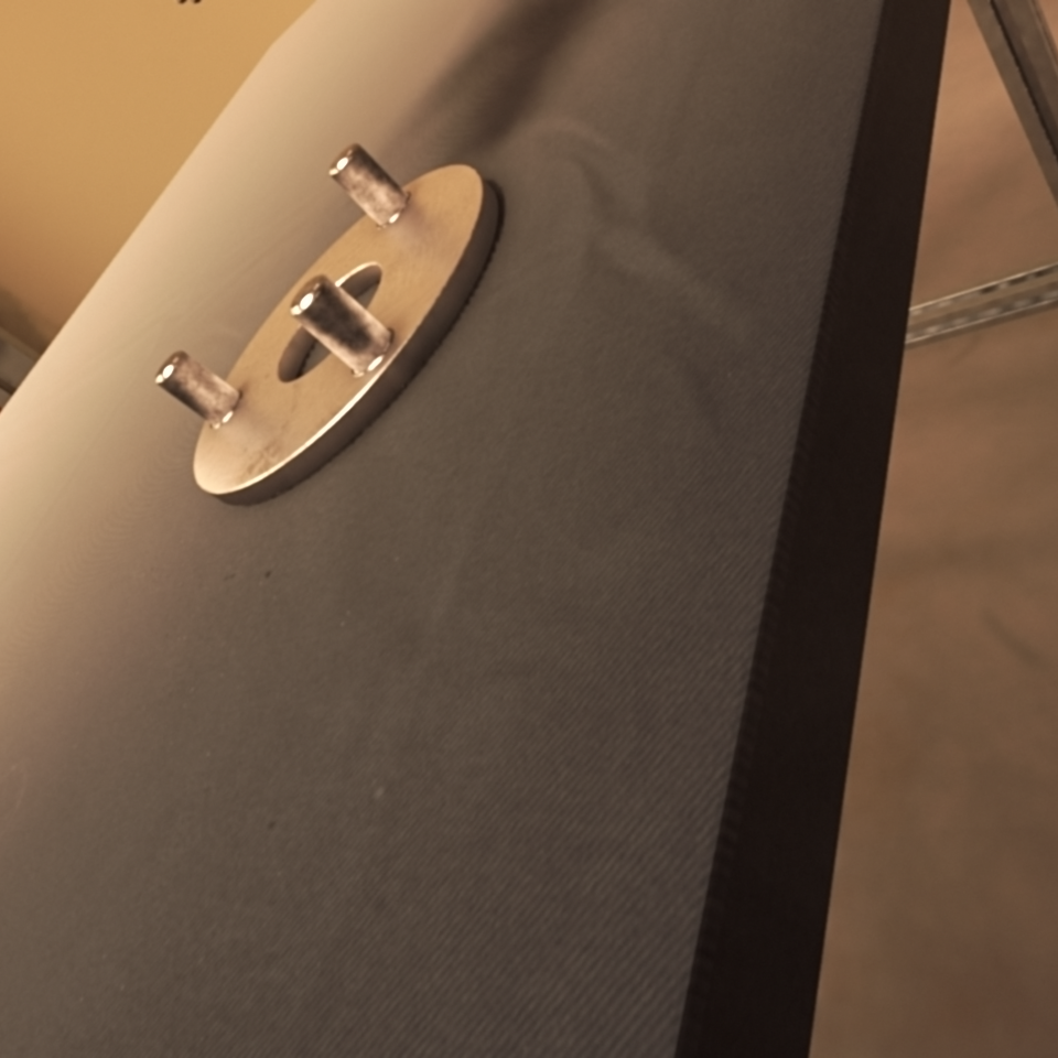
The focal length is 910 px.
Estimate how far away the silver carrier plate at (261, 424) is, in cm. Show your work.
True span ≈ 13.7 cm
Edge pixels: (196, 478), (459, 165)
Span in pixels = sqrt((459 - 196)^2 + (478 - 165)^2) = 409 px
Depth = focal length * true span / span in pixels = 910 * 13.7 / 409 = 30.5 cm
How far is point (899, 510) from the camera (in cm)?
127.0
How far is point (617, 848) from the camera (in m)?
0.118
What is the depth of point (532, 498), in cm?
17.8
